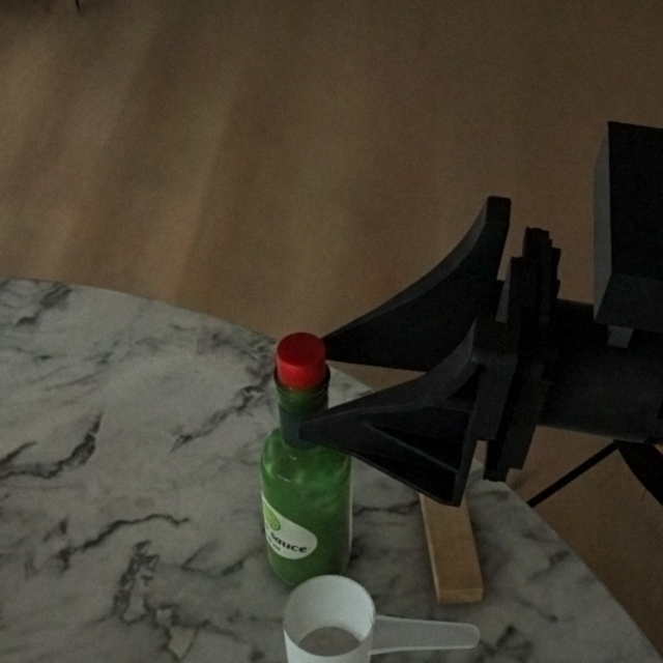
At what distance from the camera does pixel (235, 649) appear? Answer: From the look of it, pixel (235, 649) is 576 millimeters from the camera.
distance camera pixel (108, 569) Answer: In camera coordinates, pixel (108, 569) has a depth of 611 millimeters.
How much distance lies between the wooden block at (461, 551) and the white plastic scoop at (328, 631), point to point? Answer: Measured in 3D, the distance from the wooden block at (461, 551) to the white plastic scoop at (328, 631) is 88 millimeters.
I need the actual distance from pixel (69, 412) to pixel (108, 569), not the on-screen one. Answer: The estimated distance from pixel (108, 569) to pixel (69, 412) is 125 millimeters.
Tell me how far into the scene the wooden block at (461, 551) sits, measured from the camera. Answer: The camera sees the wooden block at (461, 551) at a depth of 599 millimeters.
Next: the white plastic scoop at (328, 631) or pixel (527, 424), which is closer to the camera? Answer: Of the two, the white plastic scoop at (328, 631) and pixel (527, 424), the one nearest the camera is pixel (527, 424).
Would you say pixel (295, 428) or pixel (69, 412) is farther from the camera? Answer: Comparing pixel (295, 428) with pixel (69, 412), the object at greater depth is pixel (69, 412).
